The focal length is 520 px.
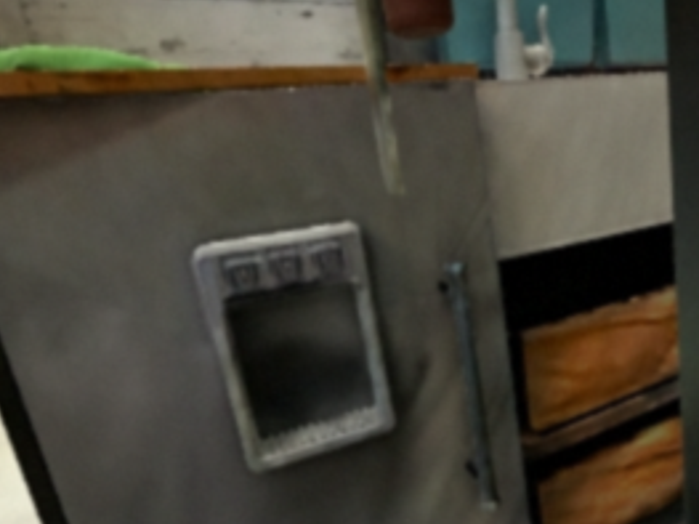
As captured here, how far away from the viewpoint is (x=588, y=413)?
0.510 metres

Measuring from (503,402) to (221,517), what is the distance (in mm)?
229

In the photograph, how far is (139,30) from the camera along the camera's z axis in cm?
60.6

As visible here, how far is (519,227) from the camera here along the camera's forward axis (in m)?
0.441

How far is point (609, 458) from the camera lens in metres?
0.512

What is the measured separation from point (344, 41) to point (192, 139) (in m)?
0.331

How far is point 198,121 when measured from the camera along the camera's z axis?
1.256 ft

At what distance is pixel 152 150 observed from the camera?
382 mm

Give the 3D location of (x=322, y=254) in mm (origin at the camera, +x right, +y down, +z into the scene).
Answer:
(-8, -3, 388)

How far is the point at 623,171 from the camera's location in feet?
1.510

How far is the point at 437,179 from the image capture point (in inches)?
15.95

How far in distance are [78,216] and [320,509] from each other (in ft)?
0.851

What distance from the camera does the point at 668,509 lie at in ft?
1.810

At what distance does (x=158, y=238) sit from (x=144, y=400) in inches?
4.24

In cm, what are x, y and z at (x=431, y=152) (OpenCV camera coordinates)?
(7.1, -8.1, 40.3)

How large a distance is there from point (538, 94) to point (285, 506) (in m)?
0.391

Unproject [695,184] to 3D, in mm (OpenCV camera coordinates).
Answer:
(139, -31, 181)

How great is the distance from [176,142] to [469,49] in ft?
1.438
